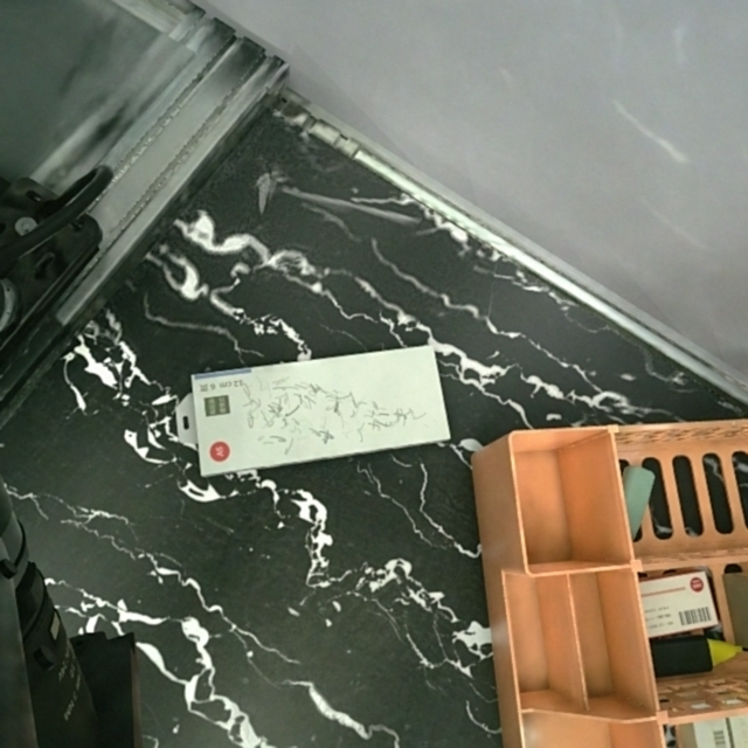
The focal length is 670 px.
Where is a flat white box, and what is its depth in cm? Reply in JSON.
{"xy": [276, 414], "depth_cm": 46.4}
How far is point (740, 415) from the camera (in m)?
0.519
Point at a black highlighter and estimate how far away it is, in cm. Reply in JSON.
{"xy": [688, 653], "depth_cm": 44.9}
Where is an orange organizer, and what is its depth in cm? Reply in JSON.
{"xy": [540, 623], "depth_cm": 45.8}
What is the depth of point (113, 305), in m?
0.481
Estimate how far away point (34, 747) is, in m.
0.080
